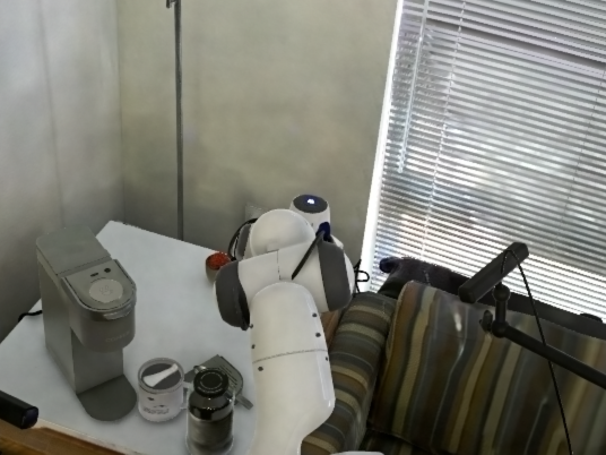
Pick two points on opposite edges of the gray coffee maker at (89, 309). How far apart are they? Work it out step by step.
True size ≈ 39.4 cm
Opposite edges: (82, 224), (100, 419)
Apparent size = √((100 - 82)² + (419 - 224)²) = 196 px
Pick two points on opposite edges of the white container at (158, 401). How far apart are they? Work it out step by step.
True size ≈ 8.6 cm
Opposite edges: (139, 401), (182, 401)
Apparent size = 182 - 139 = 43 px
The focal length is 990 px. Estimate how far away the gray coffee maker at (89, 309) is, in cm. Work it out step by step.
Depth = focal length · true size / apparent size = 990 · 39.4 / 196 = 199.0 cm
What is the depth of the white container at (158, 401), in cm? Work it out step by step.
Depth = focal length · true size / apparent size = 990 · 8.6 / 43 = 198.0 cm
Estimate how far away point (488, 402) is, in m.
2.22
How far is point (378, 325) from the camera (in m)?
2.35
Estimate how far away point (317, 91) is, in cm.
259.7
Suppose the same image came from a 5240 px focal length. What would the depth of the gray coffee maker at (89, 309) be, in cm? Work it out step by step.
Depth = focal length · true size / apparent size = 5240 · 39.4 / 196 = 1053.3 cm
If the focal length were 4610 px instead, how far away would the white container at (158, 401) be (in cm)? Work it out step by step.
Depth = focal length · true size / apparent size = 4610 · 8.6 / 43 = 922.0 cm
